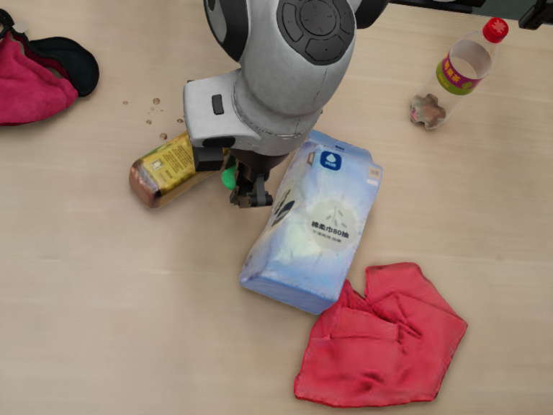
distance from pixel (93, 86) to the red cloth at (381, 351): 20.7in
the blue tissue pack at (315, 241) distance from lens: 39.5in
measured depth of the clear drink bottle at (459, 78): 42.1in
pixel (365, 284) observed depth: 42.8in
